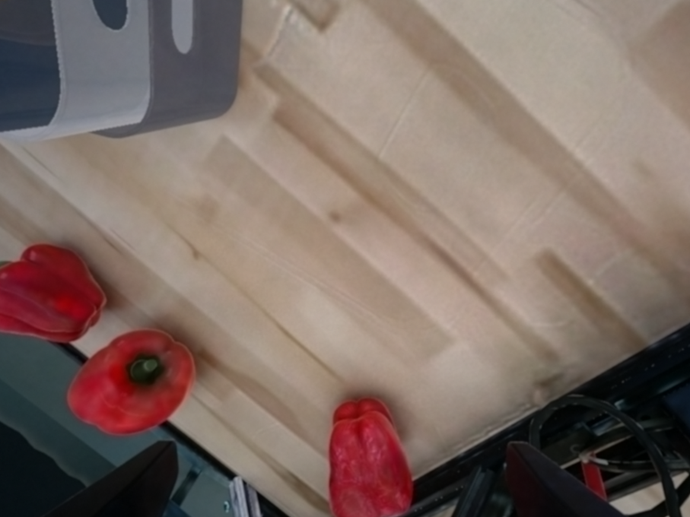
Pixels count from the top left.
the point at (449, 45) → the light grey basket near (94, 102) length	0.167 m
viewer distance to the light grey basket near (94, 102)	0.119 m
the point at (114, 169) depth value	0.254 m
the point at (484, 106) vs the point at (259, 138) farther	the point at (259, 138)
